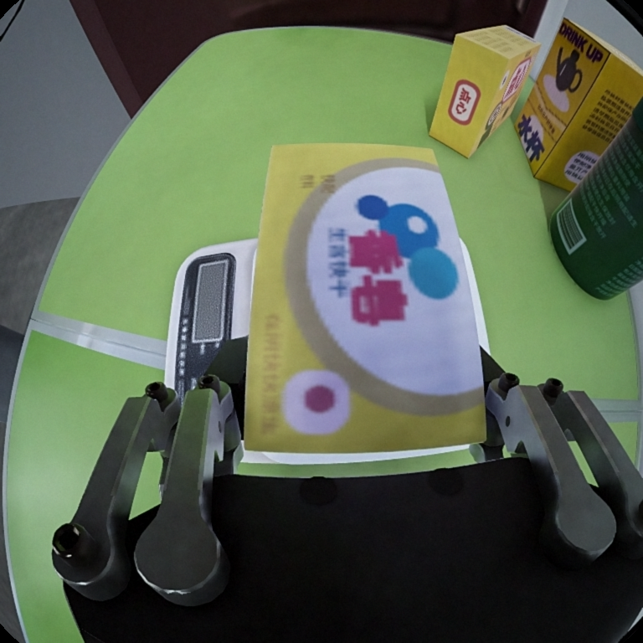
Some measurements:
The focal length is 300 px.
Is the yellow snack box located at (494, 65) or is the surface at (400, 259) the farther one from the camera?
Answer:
The yellow snack box located at (494, 65) is more distant.
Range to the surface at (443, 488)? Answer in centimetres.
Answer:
Approximately 4.0 cm.
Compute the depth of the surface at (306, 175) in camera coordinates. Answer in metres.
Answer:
Roughly 0.088 m from the viewpoint.
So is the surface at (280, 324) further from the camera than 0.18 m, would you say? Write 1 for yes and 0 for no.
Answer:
0
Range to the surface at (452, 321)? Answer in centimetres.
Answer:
The camera is 7.1 cm from the surface at (452, 321).
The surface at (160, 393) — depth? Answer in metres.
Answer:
The surface at (160, 393) sits about 0.062 m away.
